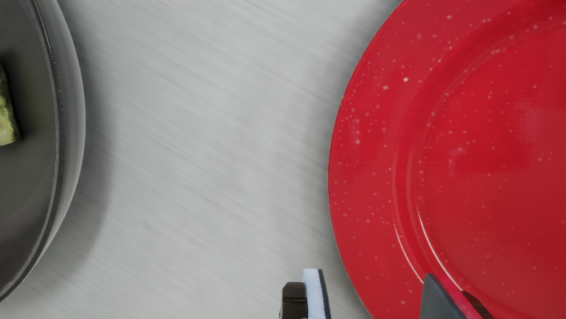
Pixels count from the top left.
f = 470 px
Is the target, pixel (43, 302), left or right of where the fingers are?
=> Horizontally, pixel (43, 302) is offset from the gripper to the left.
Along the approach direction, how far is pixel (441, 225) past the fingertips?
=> The along-axis distance from the fingertips to pixel (441, 225) works out to 10.0 centimeters.
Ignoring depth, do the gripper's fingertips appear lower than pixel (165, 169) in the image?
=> Yes.
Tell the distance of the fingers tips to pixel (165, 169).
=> The distance from the fingertips to pixel (165, 169) is 18.7 centimeters.
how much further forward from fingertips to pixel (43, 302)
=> For the fingertips to be even with pixel (43, 302), the arm must advance 18.9 centimeters.
